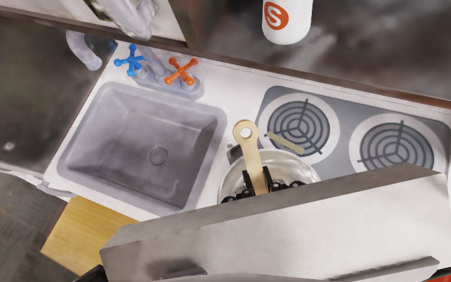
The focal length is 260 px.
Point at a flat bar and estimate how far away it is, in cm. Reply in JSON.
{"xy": [300, 151], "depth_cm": 36.6}
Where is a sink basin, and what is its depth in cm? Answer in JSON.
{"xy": [135, 126], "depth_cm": 51.4}
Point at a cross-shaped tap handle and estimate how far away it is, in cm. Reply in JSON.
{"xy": [189, 80], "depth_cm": 36.9}
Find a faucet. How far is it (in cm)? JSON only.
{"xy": [80, 46], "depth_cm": 31.7}
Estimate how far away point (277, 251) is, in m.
0.097
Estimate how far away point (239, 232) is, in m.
0.096
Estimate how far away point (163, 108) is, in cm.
45.8
